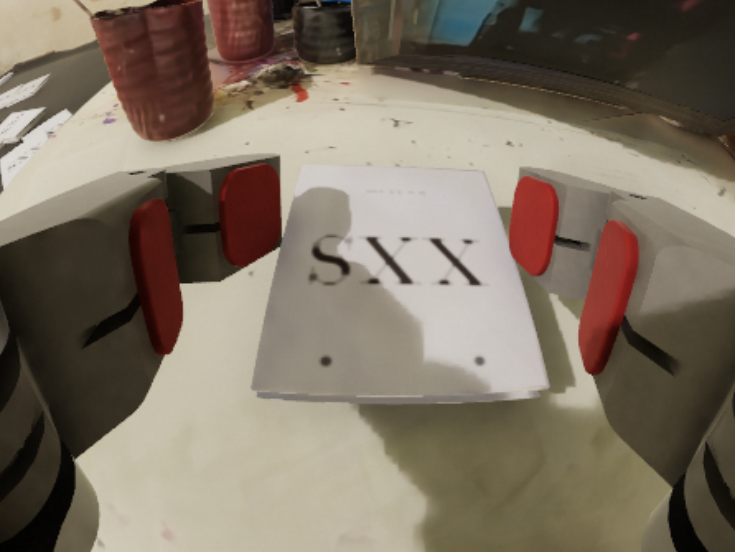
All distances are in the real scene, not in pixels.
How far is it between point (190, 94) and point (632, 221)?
0.281 metres

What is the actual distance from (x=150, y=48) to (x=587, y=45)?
32.4cm

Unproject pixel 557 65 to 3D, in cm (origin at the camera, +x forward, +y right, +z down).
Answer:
(26.5, 16.5, -18.5)

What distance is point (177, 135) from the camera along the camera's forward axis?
0.250m

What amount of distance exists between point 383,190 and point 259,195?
0.204ft

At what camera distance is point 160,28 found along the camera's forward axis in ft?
0.629

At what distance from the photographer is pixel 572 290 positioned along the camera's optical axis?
0.104m

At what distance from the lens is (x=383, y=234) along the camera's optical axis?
14.3 centimetres

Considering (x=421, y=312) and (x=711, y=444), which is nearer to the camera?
(x=711, y=444)

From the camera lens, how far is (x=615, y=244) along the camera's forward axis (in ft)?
0.201

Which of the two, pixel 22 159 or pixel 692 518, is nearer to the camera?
pixel 692 518

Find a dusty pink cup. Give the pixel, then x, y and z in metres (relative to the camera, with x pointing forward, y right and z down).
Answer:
(231,7), at (0.291, -0.139, -0.262)

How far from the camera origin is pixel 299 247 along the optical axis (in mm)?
139

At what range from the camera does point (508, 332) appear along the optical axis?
0.115 metres

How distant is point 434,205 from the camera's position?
0.155 meters

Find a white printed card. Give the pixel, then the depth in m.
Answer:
(353, 252), 0.137 m

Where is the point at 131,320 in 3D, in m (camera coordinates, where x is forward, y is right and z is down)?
(0.057, -0.042, 0.008)

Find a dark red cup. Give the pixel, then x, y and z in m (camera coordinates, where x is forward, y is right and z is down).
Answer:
[173, 58], at (0.210, -0.138, -0.150)

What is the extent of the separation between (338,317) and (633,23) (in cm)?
27.7

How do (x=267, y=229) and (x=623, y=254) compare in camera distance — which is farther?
(x=267, y=229)
